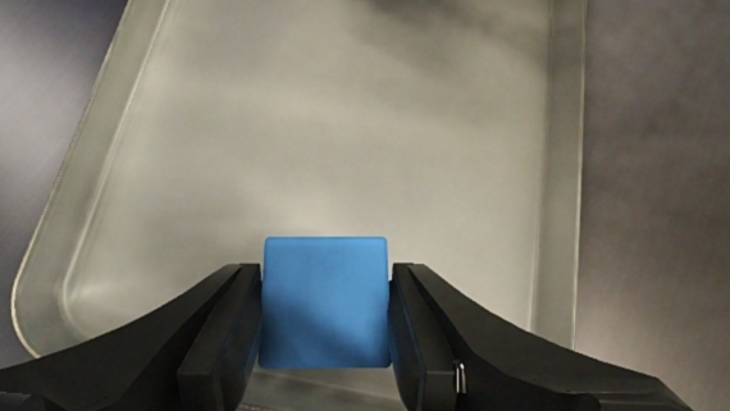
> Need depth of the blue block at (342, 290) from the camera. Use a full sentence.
The camera is separated from the blue block at (342, 290) by 0.099 metres.
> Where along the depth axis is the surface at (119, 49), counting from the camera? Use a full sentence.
In camera coordinates, the surface at (119, 49) has a depth of 0.179 metres.
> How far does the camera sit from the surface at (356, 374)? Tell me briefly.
The depth of the surface at (356, 374) is 0.163 metres.
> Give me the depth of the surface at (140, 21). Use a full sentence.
The camera is separated from the surface at (140, 21) by 0.188 metres.
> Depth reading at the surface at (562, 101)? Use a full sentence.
Along the camera's viewing axis, the surface at (562, 101) is 0.205 metres out.
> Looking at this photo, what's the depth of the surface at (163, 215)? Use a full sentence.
The camera is separated from the surface at (163, 215) by 0.171 metres.
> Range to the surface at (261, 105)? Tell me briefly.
The camera depth at the surface at (261, 105) is 0.193 metres.
